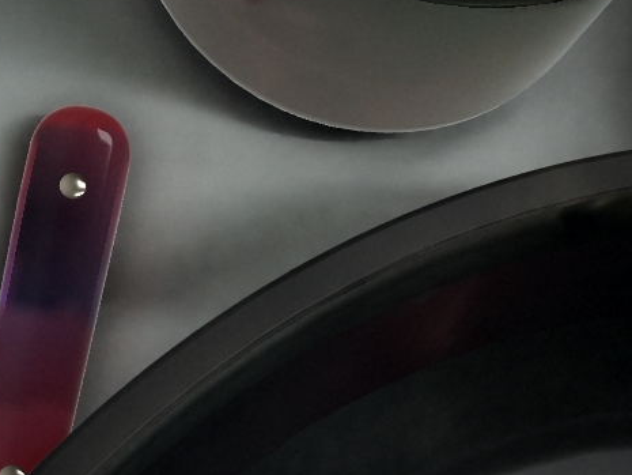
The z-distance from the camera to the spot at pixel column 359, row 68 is 21.8 cm.
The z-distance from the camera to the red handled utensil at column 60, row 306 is 22.4 cm.
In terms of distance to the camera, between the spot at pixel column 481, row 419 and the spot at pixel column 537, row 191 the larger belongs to the spot at pixel column 481, row 419.
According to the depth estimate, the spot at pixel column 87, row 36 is 25.2 cm from the camera.
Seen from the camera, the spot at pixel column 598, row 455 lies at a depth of 23.9 cm.
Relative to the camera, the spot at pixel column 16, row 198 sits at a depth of 24.1 cm.
